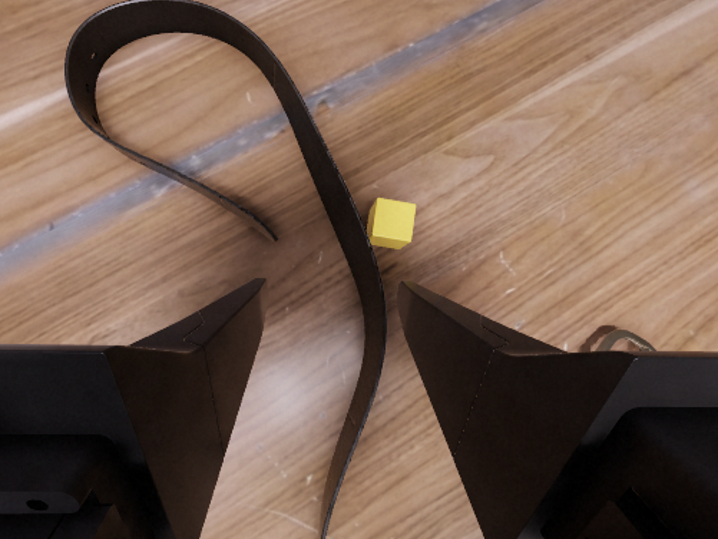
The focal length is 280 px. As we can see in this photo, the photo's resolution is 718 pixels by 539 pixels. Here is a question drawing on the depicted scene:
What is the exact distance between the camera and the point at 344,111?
21.1 cm

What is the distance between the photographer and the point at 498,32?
9.55 inches

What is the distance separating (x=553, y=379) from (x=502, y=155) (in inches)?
8.60

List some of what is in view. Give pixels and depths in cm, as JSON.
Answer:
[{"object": "dark belt", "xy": [119, 30], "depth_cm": 17.7}]

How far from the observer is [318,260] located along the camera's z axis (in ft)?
0.638

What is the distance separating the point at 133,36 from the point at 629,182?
0.392 metres

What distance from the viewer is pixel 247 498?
16.9 centimetres

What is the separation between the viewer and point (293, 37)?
21.1cm

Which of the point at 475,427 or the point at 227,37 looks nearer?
the point at 475,427

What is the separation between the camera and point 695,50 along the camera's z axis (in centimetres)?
27.1

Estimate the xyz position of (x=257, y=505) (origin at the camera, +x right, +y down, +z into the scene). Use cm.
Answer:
(-6.8, 14.9, 16.9)

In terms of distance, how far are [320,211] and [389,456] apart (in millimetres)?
172

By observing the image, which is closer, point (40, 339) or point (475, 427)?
point (475, 427)

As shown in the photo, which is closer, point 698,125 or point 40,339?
point 40,339

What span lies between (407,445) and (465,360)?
0.150m

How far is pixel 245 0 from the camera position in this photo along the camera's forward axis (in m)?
0.208

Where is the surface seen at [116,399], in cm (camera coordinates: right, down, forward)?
(-3.2, 1.7, 3.2)

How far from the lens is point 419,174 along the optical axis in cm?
21.6
